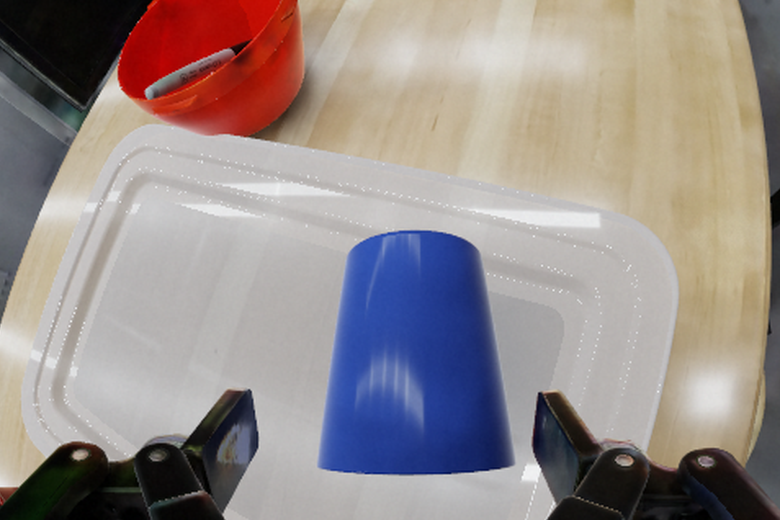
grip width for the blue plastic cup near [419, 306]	6.5 cm
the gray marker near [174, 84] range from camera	24.3 cm
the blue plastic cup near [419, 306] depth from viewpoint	16.4 cm
